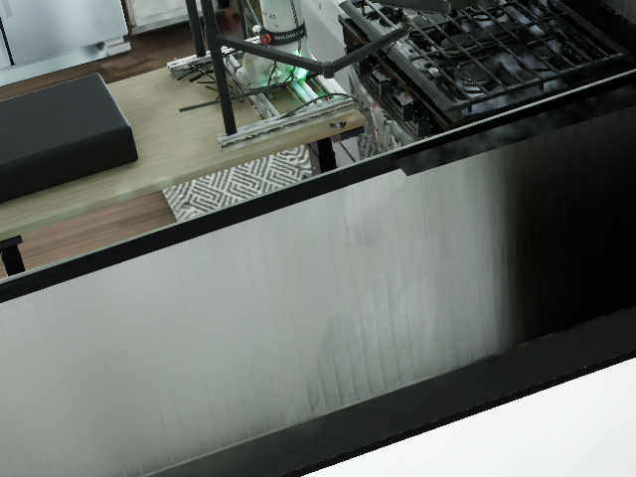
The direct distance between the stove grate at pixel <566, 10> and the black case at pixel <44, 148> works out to 1.50m.
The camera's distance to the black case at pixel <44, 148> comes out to 3.48m.
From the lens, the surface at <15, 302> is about 3.19m away.
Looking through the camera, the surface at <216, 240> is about 3.29m away.
